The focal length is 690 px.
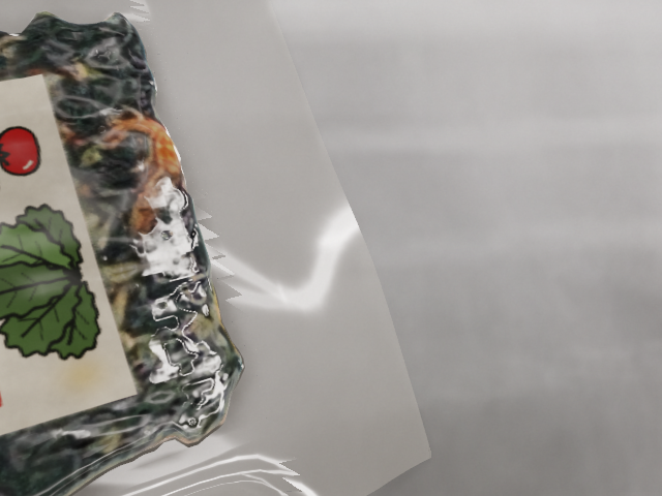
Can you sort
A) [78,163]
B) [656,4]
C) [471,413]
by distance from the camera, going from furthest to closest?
[656,4]
[471,413]
[78,163]

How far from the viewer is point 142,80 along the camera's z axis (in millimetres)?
217

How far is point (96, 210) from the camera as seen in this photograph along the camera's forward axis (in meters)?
0.196

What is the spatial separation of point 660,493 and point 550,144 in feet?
0.427

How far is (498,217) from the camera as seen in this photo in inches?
9.79

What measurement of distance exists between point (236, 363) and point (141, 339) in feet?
0.091

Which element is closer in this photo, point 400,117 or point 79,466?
point 79,466

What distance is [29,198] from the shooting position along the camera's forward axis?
0.192 metres

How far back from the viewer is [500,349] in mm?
234

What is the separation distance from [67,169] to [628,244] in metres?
0.200

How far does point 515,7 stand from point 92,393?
21.8 cm

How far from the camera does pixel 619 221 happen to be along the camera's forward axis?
0.263 metres

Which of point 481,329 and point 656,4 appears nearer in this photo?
point 481,329

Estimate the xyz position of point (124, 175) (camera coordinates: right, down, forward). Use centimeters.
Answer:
(-6.1, -2.1, 20.2)

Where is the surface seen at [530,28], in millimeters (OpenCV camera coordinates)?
(81, -89, 279)

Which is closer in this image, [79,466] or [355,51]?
[79,466]

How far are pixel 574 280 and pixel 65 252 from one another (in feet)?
0.566

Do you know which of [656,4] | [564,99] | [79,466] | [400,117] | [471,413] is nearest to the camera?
[79,466]

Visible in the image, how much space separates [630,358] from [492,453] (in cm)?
6.6

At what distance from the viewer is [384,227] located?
235mm

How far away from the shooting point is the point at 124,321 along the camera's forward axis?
18.9 centimetres

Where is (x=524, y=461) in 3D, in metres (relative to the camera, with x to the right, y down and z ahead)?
(0.063, 0.070, 0.224)

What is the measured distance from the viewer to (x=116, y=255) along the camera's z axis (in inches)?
7.64
